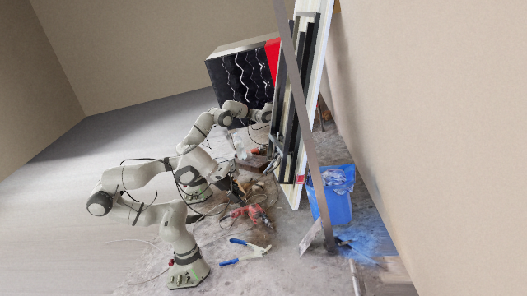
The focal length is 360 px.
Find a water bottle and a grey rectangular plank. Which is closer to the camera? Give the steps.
Water bottle: at (239, 144), depth ≈ 272.1 cm
Grey rectangular plank: at (308, 238), depth ≈ 177.5 cm
Compare the depths: 177.5 < 272.1
Answer: grey rectangular plank
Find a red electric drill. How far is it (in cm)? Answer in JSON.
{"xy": [261, 219], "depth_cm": 203.9}
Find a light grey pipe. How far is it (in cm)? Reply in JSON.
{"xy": [357, 290], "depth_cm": 147.8}
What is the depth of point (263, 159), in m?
2.693
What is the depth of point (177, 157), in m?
1.615
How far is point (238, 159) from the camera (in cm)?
280.2
